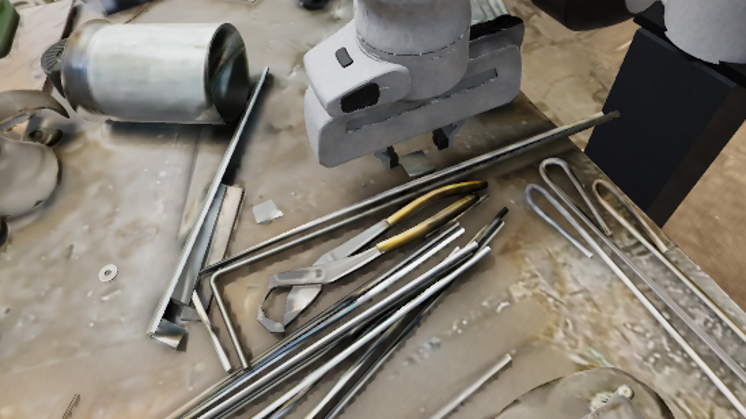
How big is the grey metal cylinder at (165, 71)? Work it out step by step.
Physical size: about 20.0 cm
Edge pixels: (61, 69), (249, 73)
Apparent size = sqrt((249 - 61)^2 + (73 - 69)^2) = 188 px
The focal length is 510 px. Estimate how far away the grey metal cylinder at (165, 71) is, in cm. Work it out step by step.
Distance = focal length * physical size / apparent size = 510 * 20.0 / 188 = 54.3 cm
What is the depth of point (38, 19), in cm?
74.8
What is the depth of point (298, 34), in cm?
68.1
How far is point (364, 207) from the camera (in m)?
0.505
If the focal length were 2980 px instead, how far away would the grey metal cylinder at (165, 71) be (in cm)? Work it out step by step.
Distance = focal length * physical size / apparent size = 2980 * 20.0 / 188 = 317.0 cm
